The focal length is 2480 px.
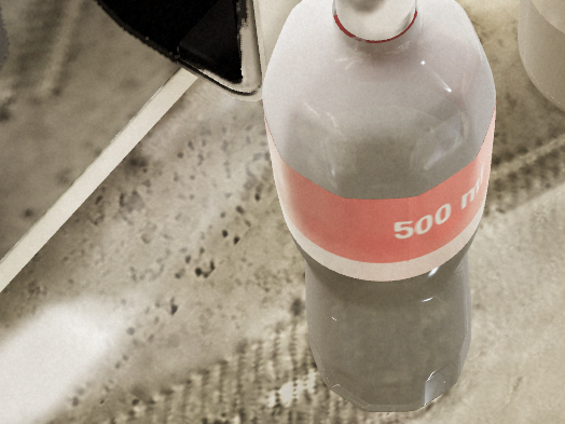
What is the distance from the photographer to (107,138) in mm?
753

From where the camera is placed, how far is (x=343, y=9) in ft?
1.981

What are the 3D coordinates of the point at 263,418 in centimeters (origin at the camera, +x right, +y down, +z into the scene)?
(-0.6, 6.3, 76.2)

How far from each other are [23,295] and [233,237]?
0.227ft

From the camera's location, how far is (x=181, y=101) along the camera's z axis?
823 mm

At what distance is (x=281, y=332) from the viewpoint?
2.548ft

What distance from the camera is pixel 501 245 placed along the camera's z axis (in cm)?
78.8

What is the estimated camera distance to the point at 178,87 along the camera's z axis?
785 mm

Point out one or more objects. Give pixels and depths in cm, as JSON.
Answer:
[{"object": "plastic bottle", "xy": [339, 133], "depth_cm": 61.9}]

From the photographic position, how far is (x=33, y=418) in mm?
767

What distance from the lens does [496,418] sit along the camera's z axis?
0.757m

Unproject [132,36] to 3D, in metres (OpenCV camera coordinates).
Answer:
(-0.044, -0.052, 0.732)
